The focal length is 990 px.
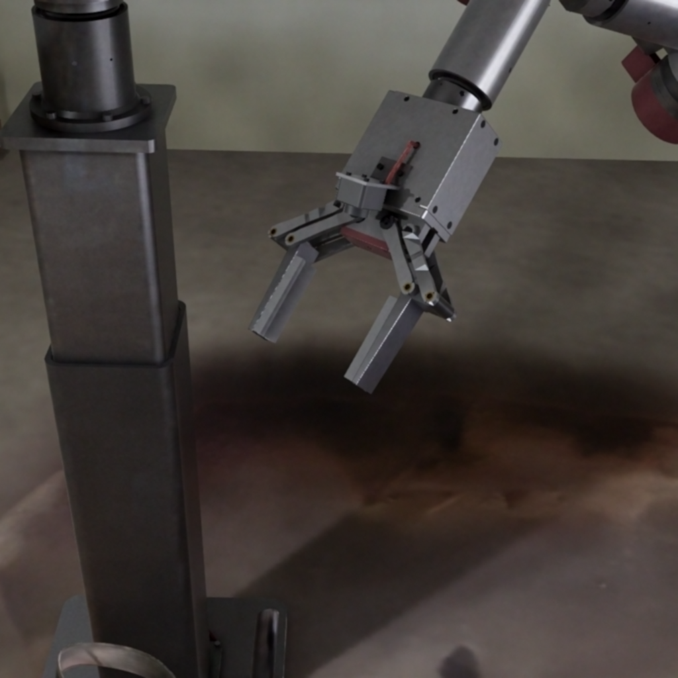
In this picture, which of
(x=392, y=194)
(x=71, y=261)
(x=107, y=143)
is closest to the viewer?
(x=392, y=194)

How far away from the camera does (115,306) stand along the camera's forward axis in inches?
46.85

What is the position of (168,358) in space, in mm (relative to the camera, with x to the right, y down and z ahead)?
(-215, 25, 1256)

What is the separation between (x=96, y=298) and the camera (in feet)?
3.885

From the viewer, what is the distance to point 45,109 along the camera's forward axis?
3.582 feet

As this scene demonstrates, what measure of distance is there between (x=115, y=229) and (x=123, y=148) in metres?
0.108

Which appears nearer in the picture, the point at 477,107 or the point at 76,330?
the point at 477,107

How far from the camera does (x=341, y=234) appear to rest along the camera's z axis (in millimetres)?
692

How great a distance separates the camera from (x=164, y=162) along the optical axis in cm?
119.9

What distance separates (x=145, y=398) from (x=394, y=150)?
675 millimetres

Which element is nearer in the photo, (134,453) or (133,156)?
(133,156)

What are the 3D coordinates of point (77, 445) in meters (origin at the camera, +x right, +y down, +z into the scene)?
(-0.342, 0.139, 1.302)

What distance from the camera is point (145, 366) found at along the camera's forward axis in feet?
4.049

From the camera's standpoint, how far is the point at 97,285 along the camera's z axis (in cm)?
117.4

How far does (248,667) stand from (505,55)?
53.72 inches

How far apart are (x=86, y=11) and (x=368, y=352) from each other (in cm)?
58.3

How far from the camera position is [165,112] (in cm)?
112.2

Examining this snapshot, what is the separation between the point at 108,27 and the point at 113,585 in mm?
807

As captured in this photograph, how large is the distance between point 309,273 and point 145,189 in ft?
1.499

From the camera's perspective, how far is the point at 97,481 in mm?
1337

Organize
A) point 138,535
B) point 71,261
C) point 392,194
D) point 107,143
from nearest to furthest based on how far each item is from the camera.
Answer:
point 392,194 < point 107,143 < point 71,261 < point 138,535

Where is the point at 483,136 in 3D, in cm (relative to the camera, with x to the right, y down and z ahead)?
(9.6, -13.5, 66.5)
